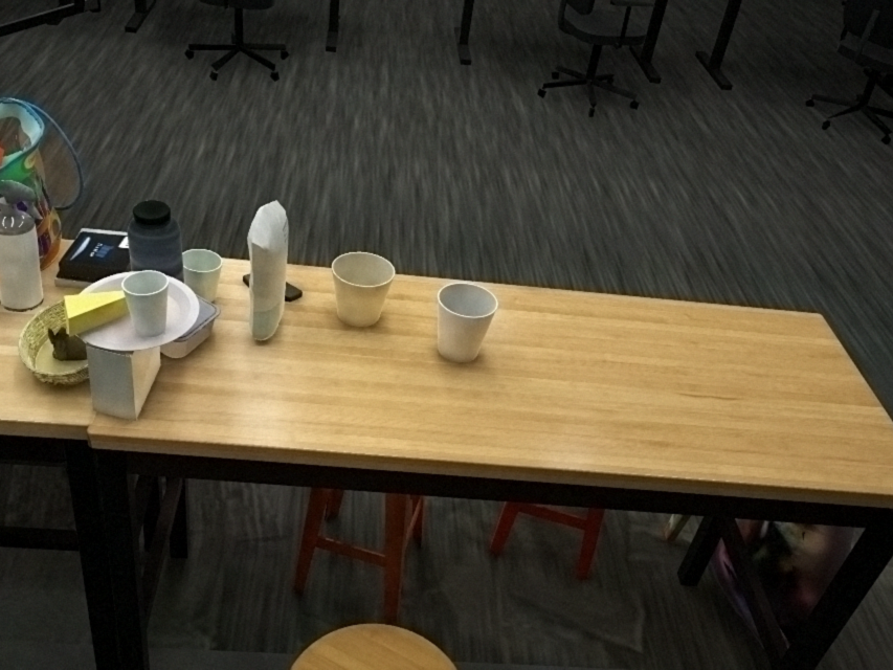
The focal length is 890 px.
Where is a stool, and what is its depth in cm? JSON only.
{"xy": [396, 520], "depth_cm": 228.1}
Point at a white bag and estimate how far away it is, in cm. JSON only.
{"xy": [268, 296], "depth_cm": 173.8}
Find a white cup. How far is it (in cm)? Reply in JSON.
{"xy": [460, 335], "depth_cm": 177.7}
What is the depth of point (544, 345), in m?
1.915
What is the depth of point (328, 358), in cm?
179.3
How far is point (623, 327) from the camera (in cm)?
200.8
